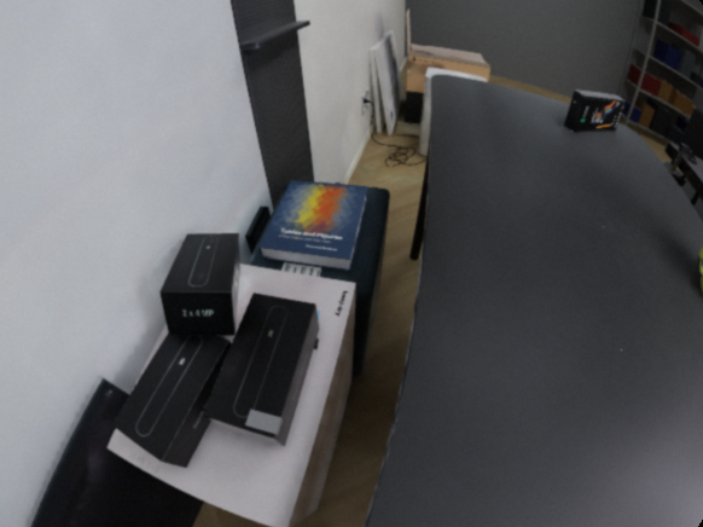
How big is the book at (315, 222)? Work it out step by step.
True size: about 20.8 cm
Endpoints: (273, 216), (360, 229)
Apparent size = sqrt((360 - 273)^2 + (229 - 216)^2) = 88 px
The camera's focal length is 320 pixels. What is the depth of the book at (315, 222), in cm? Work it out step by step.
Depth = focal length * true size / apparent size = 320 * 20.8 / 88 = 75.6 cm
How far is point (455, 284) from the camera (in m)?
0.311
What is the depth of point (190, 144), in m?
0.531
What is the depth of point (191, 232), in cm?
59.9
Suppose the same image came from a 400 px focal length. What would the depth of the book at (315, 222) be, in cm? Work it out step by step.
Depth = focal length * true size / apparent size = 400 * 20.8 / 88 = 94.5 cm
